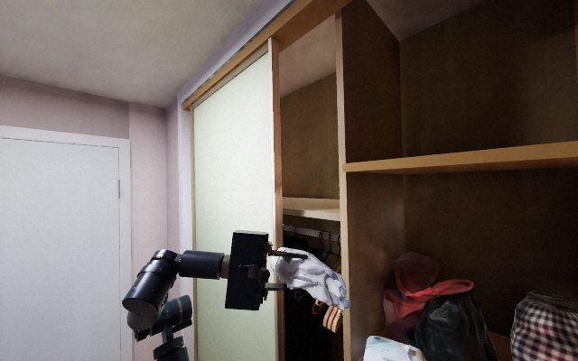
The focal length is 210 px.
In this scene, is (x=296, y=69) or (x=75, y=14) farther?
(x=296, y=69)

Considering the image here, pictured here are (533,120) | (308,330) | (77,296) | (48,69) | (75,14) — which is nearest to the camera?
(533,120)

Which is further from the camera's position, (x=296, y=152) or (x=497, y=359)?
(x=296, y=152)

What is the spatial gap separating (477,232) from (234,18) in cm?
115.5

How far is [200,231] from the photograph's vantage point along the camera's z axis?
1.16 m

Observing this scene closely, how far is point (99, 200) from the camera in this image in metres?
1.34

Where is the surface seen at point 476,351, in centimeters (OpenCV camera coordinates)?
(46.2, 42.2, 51.5)

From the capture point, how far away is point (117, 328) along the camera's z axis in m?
1.39

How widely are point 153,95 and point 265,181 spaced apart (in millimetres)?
1185

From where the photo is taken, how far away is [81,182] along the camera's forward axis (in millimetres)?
1287

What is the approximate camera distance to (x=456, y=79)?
768mm

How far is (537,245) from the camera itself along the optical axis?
631 millimetres

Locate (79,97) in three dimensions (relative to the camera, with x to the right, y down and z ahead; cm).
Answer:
(-131.0, -51.8, 130.9)

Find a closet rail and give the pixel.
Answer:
[316,233]

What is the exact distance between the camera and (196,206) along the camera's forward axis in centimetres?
121.1

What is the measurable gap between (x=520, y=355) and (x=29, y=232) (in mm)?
2076

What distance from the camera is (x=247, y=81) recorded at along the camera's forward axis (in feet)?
2.66

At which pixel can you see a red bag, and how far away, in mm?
[403, 290], 603 mm

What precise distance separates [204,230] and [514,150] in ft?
3.88
